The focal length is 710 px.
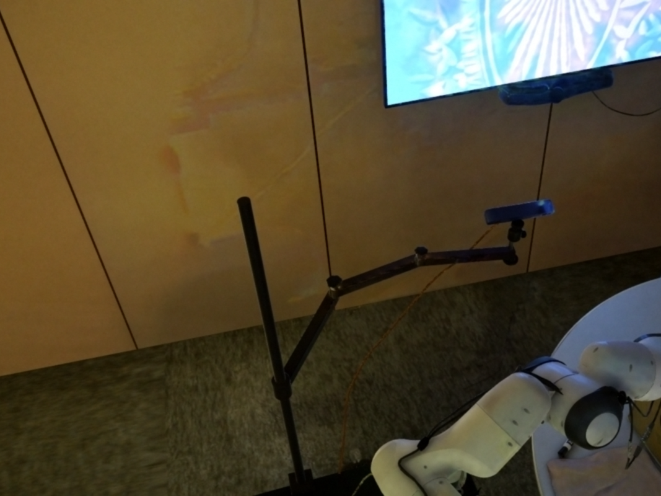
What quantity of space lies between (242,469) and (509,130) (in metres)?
1.629

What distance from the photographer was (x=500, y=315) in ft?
10.117

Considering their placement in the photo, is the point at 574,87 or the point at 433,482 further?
the point at 574,87

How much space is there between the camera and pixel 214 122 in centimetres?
244.6

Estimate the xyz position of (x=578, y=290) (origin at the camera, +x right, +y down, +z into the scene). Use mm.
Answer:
(1102, 189, 3157)

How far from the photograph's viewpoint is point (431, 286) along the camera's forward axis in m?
3.202

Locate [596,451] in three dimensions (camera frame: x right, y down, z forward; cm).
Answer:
(67.2, 51.4, 179.1)

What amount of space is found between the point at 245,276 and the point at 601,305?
4.660 feet

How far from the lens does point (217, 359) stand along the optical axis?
3.029 m

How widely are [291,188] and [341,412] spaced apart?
0.901m

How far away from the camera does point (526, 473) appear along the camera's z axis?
2.528 m

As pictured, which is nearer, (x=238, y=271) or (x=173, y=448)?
(x=173, y=448)

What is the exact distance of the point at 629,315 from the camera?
2.110m

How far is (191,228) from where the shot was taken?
272.8cm

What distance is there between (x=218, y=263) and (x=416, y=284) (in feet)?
2.955

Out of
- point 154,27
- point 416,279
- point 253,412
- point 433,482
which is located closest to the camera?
point 433,482

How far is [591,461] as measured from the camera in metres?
1.759

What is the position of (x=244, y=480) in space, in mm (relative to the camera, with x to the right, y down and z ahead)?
(-317, 856, 2594)

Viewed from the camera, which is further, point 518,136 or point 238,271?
point 238,271

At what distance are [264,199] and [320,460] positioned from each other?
100.1 centimetres

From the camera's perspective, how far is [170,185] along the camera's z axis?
8.461 ft

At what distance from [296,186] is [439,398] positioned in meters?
1.004

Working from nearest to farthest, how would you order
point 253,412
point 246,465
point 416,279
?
point 246,465 → point 253,412 → point 416,279
